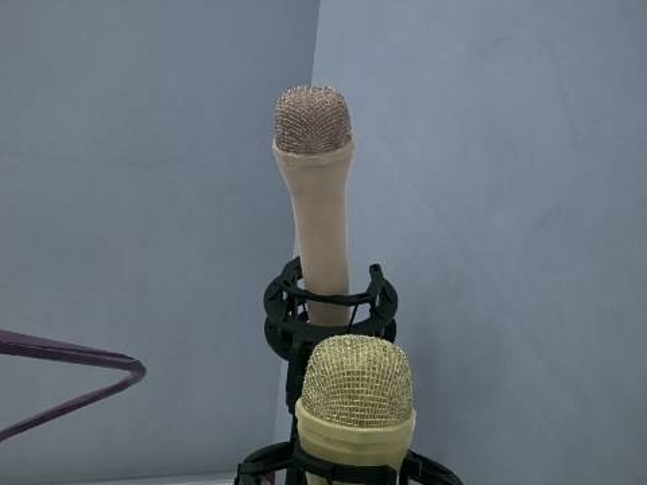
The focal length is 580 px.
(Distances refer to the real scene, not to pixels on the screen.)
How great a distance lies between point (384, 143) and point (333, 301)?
0.220m

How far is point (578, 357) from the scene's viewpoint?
1.085ft

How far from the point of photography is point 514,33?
1.326 ft

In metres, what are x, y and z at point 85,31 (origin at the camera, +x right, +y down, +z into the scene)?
(-0.276, -0.244, 0.663)

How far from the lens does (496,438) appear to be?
38.6cm

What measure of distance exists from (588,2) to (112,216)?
55.3 centimetres

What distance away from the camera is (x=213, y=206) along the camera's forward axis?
2.431 feet

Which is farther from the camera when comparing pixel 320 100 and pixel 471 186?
pixel 471 186

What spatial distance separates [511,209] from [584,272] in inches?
2.97

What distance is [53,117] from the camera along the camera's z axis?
0.660 metres

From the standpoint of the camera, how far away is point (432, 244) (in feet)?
1.568

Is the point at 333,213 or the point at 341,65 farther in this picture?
the point at 341,65

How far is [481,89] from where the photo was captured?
433mm

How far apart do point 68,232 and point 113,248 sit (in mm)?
55

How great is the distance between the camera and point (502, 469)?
37.9cm

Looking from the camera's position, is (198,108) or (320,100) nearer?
(320,100)

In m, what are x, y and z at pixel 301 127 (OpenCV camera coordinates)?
(-0.013, -0.067, 0.334)
